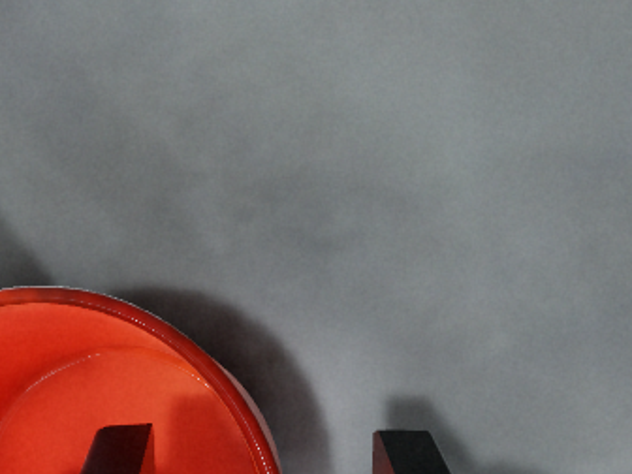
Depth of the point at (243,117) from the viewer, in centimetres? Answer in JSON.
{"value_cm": 12.8}
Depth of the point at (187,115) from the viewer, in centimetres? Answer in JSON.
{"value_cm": 12.8}
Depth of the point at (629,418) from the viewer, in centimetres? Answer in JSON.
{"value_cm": 11.8}
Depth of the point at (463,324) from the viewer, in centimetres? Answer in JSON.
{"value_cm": 12.1}
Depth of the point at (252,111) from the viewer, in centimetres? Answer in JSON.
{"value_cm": 12.8}
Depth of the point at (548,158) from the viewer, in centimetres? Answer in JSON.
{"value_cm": 12.4}
